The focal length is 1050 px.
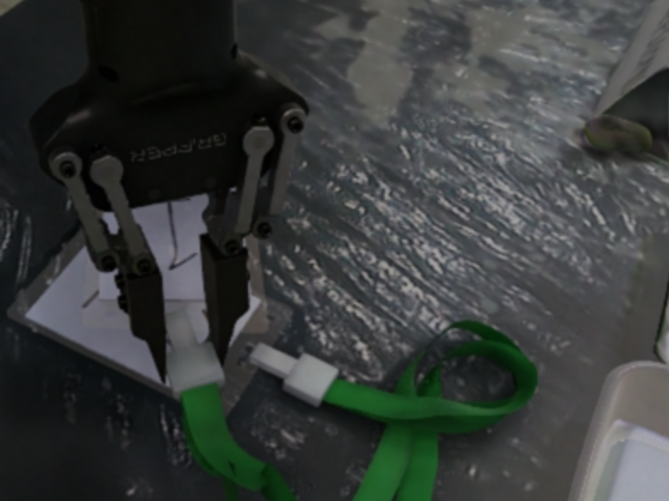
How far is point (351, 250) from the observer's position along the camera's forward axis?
55.3 cm

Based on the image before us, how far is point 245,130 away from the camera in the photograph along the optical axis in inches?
13.64

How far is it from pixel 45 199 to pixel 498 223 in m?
0.246

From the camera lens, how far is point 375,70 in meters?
0.664

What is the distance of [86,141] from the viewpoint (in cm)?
33.0

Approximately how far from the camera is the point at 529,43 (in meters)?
0.710

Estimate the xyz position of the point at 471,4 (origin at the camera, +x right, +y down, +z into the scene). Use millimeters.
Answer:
(93, -169, 733)

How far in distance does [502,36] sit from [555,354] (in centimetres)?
26.7

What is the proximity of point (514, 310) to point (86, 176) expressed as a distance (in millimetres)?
272

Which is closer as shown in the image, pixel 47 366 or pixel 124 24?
pixel 124 24

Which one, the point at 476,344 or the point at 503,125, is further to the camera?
the point at 503,125

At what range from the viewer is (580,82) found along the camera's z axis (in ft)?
2.255

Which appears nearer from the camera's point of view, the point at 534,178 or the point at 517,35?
the point at 534,178

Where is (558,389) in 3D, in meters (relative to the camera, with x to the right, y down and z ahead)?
(0.105, 0.066, 0.512)

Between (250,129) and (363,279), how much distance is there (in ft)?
0.678

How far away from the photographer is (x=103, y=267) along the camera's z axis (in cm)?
35.6

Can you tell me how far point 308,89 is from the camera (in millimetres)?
641
